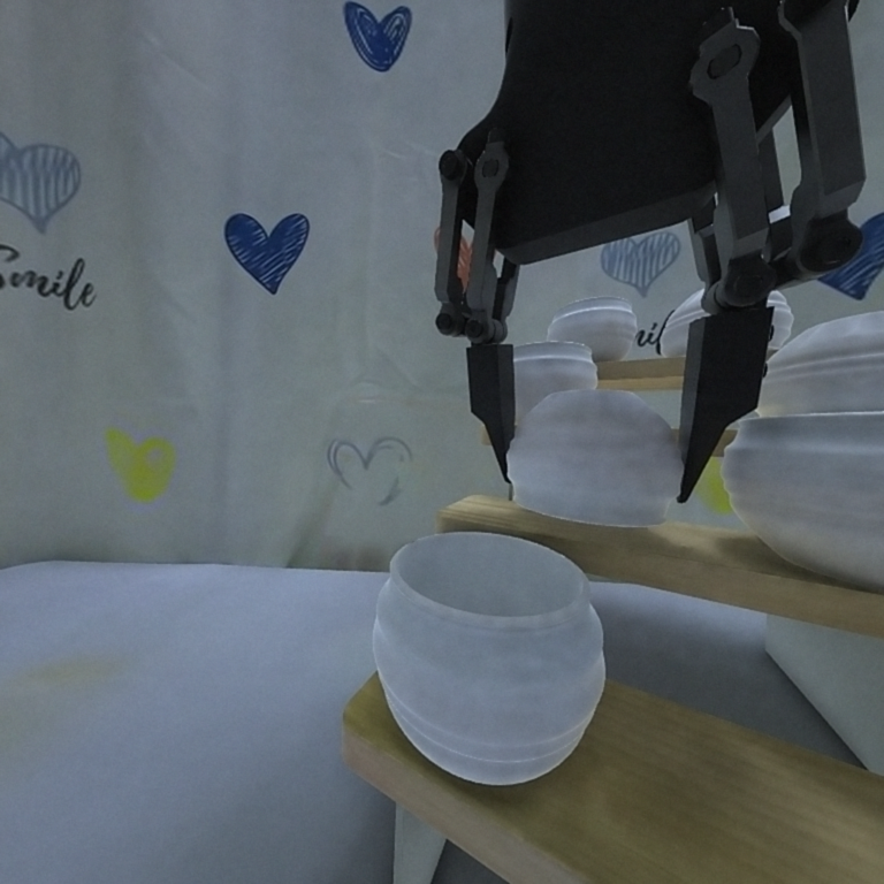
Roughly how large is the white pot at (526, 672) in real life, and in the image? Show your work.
Physical size ≈ 5.1 cm
Edge pixels: (375, 658), (604, 658)
Size in pixels = 604 − 375 = 229 px
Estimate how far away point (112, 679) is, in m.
0.155
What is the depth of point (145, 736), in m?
0.127
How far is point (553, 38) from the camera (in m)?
0.075
